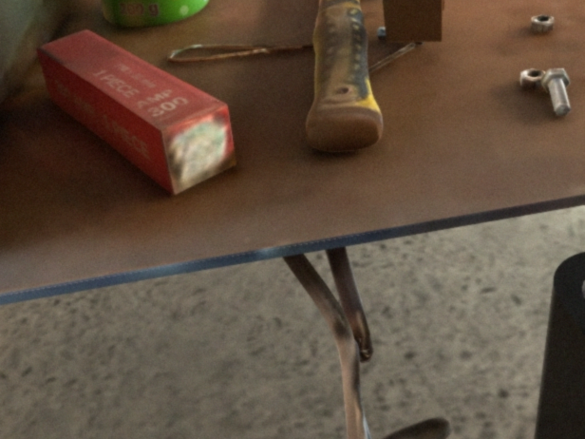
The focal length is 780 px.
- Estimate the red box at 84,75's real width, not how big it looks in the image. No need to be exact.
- 5 centimeters
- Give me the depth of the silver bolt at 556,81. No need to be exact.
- 43 centimeters
